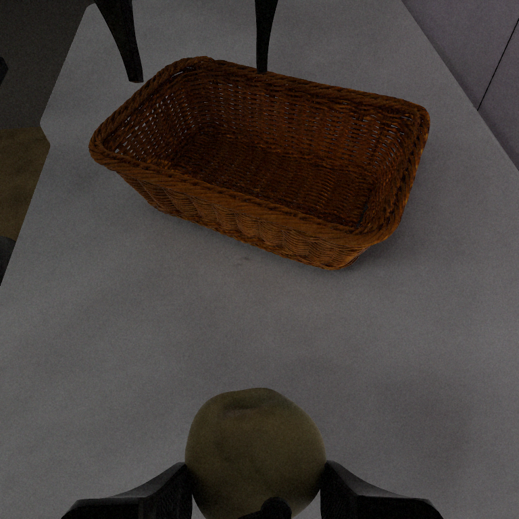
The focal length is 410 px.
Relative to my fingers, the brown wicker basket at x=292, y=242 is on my right.
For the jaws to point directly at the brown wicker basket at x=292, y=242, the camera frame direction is up.
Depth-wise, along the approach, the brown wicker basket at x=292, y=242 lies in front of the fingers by 162mm.
